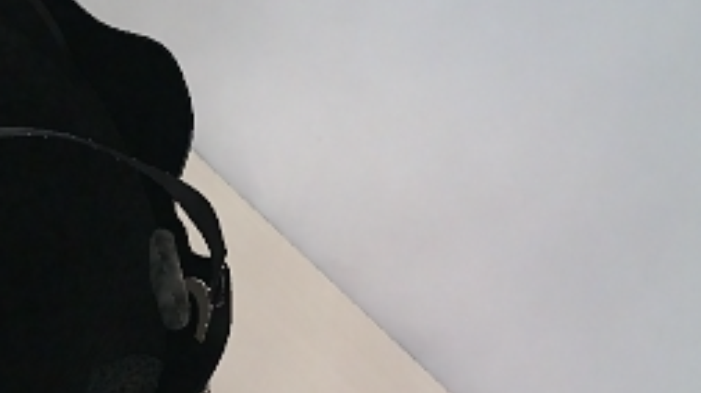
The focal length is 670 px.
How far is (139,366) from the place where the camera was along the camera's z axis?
24.6 cm

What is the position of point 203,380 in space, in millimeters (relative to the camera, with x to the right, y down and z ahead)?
(-54, 68, 234)

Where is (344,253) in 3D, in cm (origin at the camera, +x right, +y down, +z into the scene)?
(-0.7, 5.7, 65.5)

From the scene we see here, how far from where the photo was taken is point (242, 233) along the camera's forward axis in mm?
606

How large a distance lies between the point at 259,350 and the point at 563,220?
29.2cm

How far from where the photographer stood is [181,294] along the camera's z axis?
240mm

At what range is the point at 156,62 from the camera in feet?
0.98

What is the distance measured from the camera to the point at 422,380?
2.170 ft

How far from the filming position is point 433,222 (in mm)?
630

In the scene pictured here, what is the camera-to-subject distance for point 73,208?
318 millimetres

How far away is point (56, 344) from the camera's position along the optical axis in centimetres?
29.4

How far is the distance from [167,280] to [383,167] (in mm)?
396

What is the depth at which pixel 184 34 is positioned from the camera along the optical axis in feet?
2.01

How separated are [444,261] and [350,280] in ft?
0.31

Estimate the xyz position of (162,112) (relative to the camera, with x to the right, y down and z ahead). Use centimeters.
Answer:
(-8.7, -3.8, 30.5)
